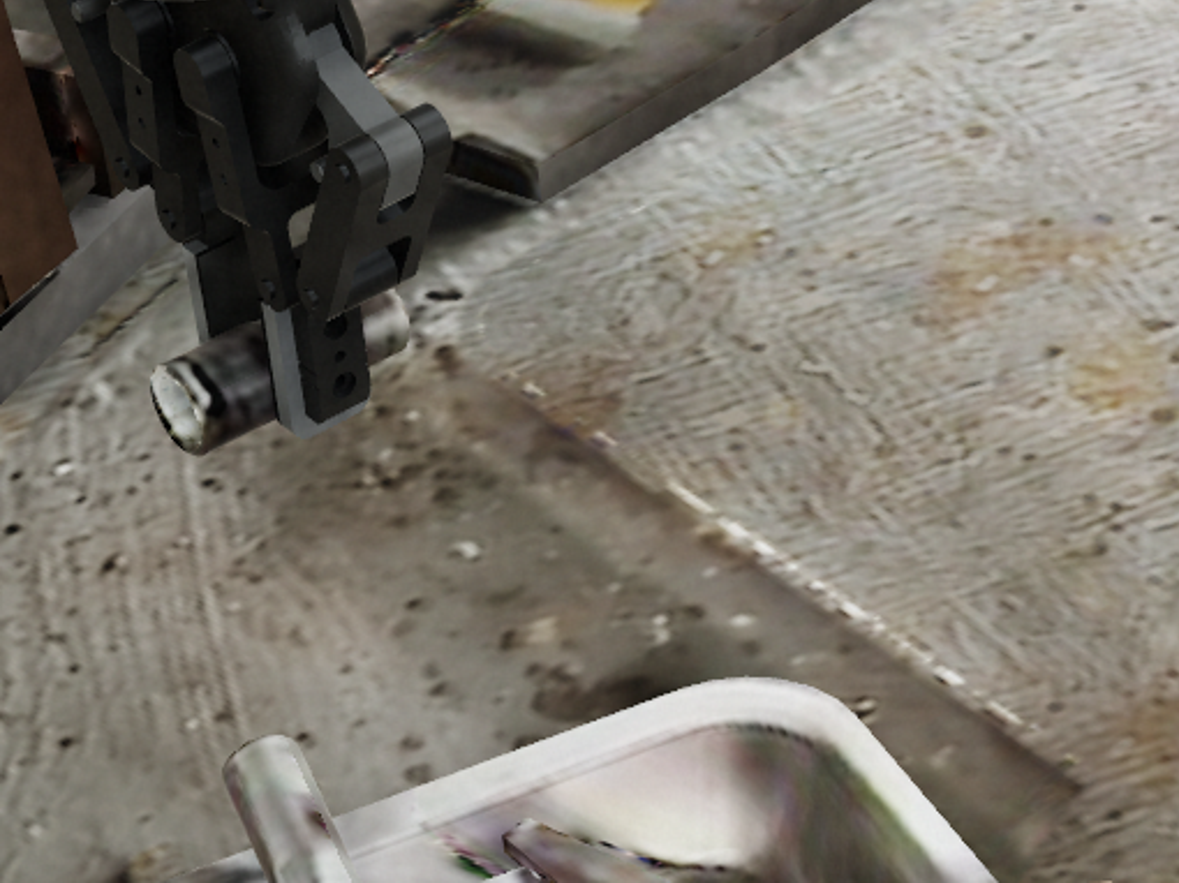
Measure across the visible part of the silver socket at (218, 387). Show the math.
Actual size ≈ 2.3 cm
Endpoints: (198, 346), (243, 436)
Size in pixels = √((243 − 198)² + (436 − 346)²) = 101 px
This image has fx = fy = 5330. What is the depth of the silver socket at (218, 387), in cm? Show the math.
Distance = focal length × actual size ÷ size in pixels = 5330 × 2.3 ÷ 101 = 121.4 cm
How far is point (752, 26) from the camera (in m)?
1.50
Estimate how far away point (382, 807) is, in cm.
119.2
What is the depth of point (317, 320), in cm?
117.1
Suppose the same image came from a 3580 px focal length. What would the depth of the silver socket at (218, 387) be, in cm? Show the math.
Distance = focal length × actual size ÷ size in pixels = 3580 × 2.3 ÷ 101 = 81.5 cm
